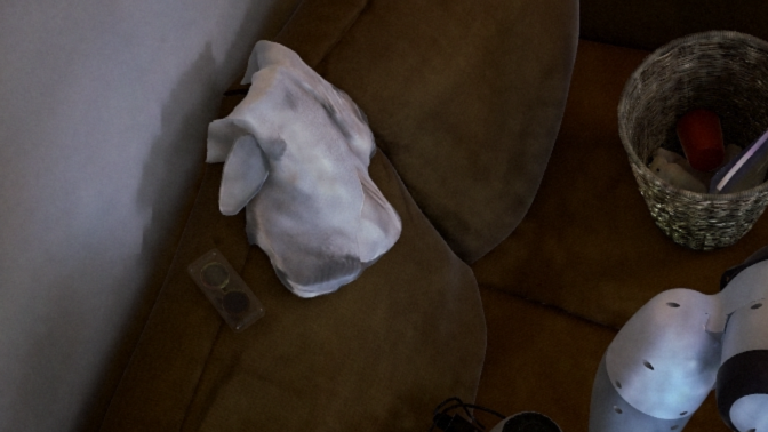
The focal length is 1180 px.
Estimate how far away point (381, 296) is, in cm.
156.2
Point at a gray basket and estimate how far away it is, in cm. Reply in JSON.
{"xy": [646, 113], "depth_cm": 182.3}
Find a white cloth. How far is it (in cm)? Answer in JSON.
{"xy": [266, 137], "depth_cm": 149.4}
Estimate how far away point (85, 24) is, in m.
1.295
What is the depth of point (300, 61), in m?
1.566
